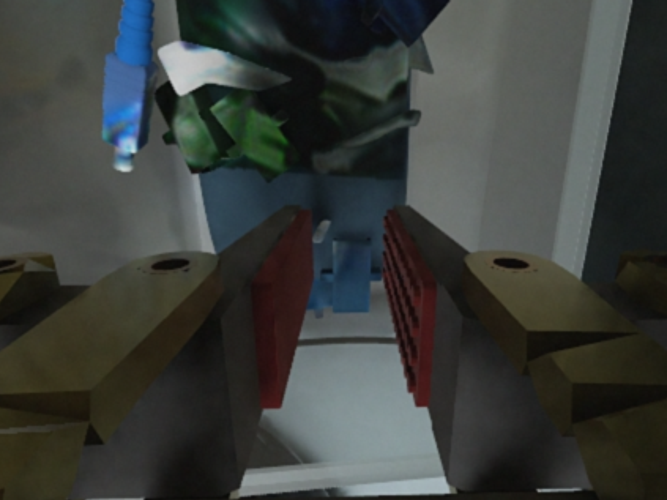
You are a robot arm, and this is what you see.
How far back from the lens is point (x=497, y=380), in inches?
1.6 in
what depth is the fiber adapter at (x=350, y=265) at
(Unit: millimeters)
125 mm
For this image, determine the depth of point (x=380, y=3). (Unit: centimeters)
9.1 cm
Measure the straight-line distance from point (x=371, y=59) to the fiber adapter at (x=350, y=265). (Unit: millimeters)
63 mm
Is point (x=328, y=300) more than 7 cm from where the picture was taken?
yes
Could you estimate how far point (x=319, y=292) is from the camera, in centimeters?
13.8 cm
